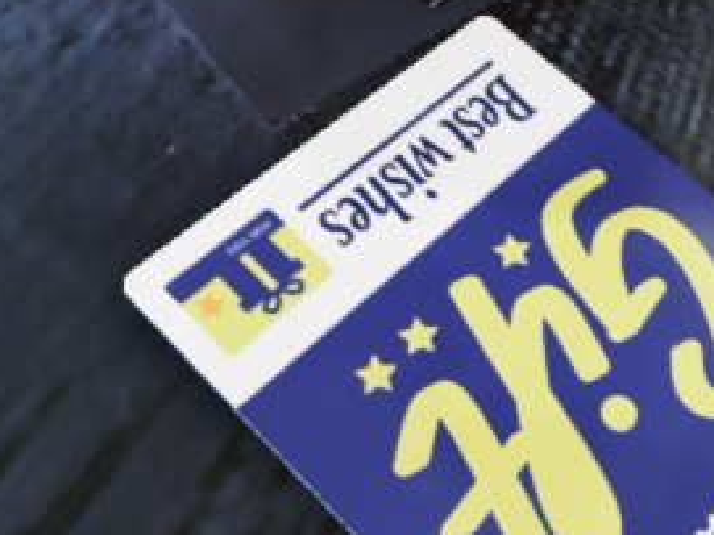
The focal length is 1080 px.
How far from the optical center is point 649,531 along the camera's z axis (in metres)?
0.17

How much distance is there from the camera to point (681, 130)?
21.1 centimetres

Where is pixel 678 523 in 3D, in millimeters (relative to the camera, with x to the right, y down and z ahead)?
(52, 41, 174)

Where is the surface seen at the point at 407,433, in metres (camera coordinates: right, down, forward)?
(0.009, 0.026, 0.180)

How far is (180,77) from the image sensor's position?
0.21 meters

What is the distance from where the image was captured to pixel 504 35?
21.8 cm

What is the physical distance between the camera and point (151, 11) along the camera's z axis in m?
0.22

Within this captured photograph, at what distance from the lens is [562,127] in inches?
8.19

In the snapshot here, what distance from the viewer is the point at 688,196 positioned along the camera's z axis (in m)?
0.20

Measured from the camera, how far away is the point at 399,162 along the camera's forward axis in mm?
203

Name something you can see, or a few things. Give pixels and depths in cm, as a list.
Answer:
- dark blue gift card (604, 499): 17.5 cm
